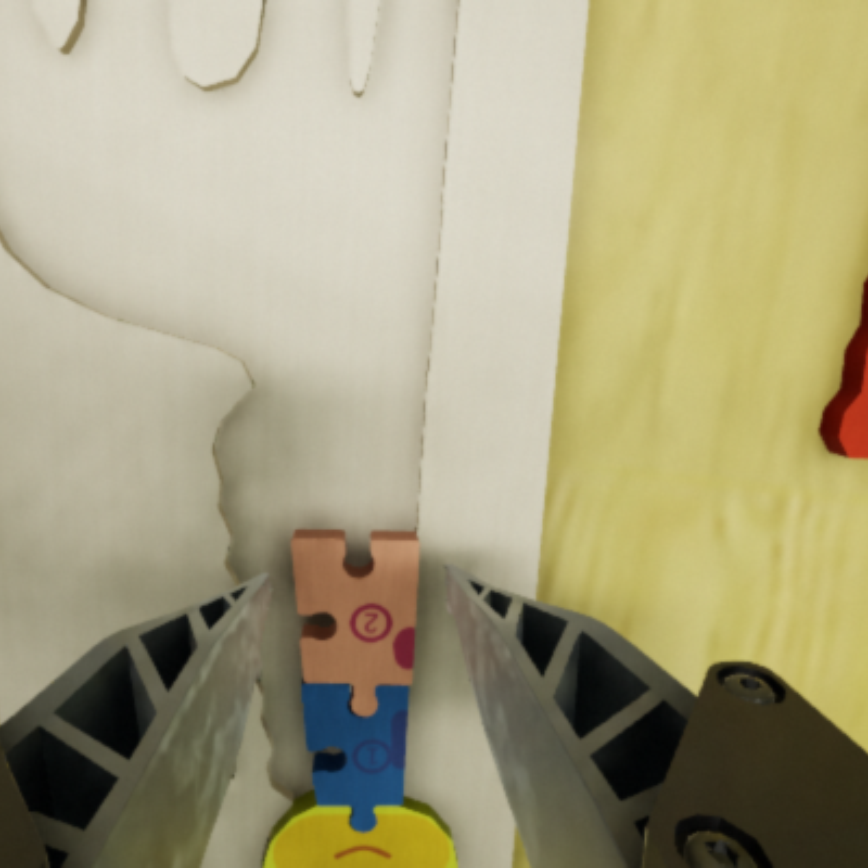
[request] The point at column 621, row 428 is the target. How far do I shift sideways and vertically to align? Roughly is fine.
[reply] right: 7 centimeters and up: 3 centimeters
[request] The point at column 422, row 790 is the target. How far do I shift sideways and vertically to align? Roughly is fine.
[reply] right: 2 centimeters and down: 6 centimeters
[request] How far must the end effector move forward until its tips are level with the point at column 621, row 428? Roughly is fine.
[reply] 2 centimeters
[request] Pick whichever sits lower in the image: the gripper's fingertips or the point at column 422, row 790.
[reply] the point at column 422, row 790
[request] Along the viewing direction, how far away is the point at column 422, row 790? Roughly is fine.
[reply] 15 centimeters
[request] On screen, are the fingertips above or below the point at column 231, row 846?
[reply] above
